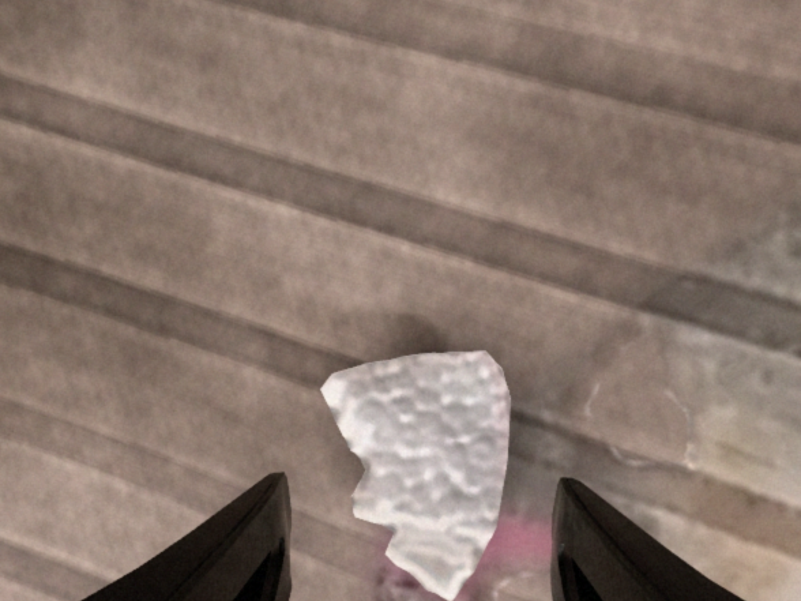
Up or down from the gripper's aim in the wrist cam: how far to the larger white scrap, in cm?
0.6 cm up
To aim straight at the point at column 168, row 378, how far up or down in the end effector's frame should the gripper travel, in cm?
0.6 cm up
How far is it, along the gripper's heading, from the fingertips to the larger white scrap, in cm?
around 1.2 cm
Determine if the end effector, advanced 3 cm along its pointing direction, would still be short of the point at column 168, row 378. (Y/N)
Y
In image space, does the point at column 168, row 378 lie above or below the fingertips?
above
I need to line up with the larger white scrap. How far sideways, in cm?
0.6 cm right
